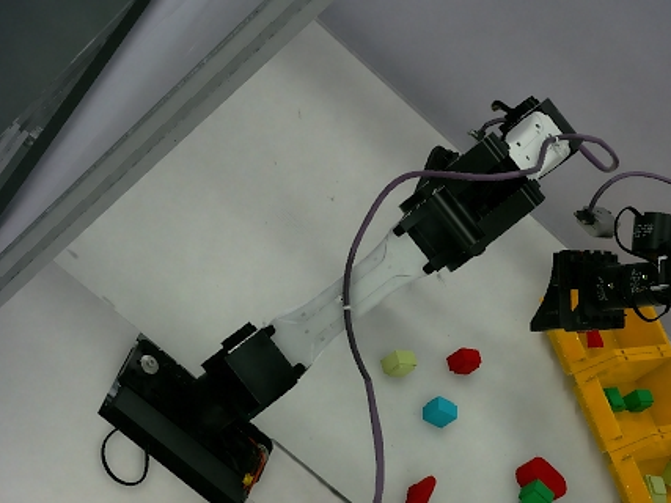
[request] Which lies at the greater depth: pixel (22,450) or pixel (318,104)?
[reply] pixel (318,104)
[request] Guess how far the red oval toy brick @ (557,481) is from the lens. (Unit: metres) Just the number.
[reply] 2.31
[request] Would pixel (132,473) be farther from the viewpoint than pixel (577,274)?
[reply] Nope.
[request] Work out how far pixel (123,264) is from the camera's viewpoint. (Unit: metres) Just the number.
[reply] 2.05
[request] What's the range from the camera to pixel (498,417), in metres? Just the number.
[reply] 2.35
